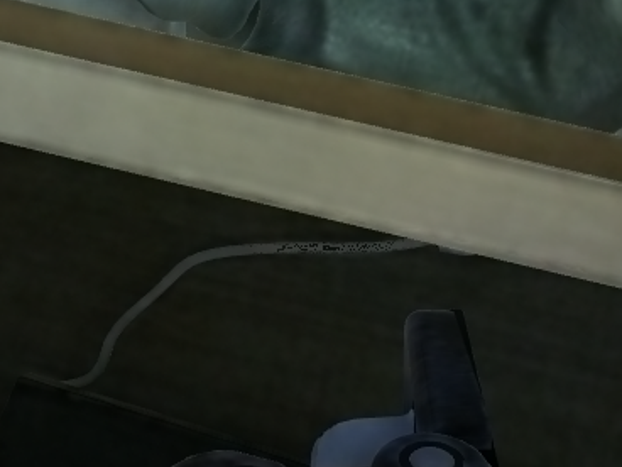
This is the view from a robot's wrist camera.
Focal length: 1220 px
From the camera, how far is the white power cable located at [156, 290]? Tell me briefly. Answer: In camera coordinates, the white power cable located at [156, 290] has a depth of 0.952 m.
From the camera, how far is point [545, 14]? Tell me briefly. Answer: In camera coordinates, point [545, 14] has a depth of 0.315 m.
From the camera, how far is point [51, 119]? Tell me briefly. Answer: In camera coordinates, point [51, 119] has a depth of 0.234 m.
